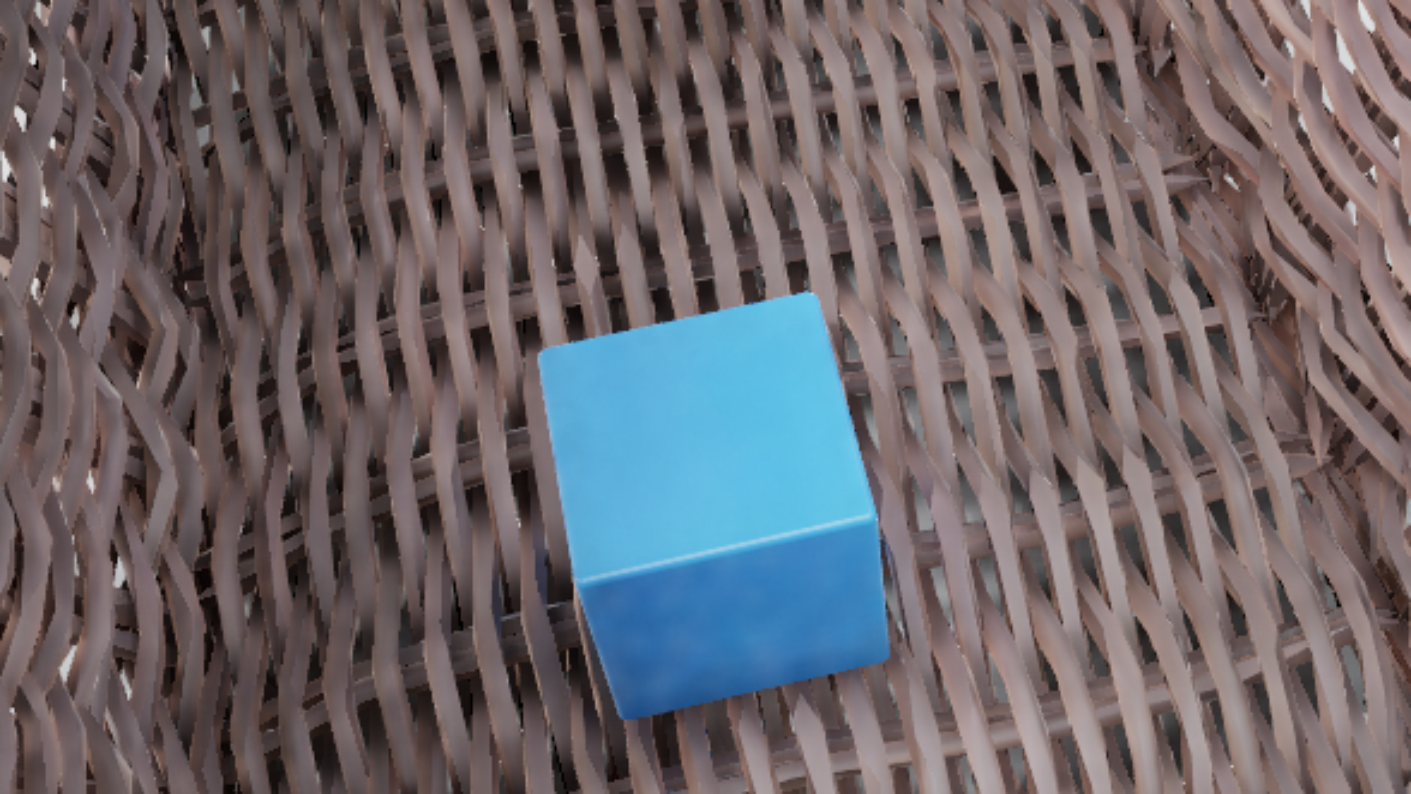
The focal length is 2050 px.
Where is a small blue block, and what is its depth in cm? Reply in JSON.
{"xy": [680, 560], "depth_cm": 19.3}
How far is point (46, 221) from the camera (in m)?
0.242
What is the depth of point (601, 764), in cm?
21.4
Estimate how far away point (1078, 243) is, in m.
0.255
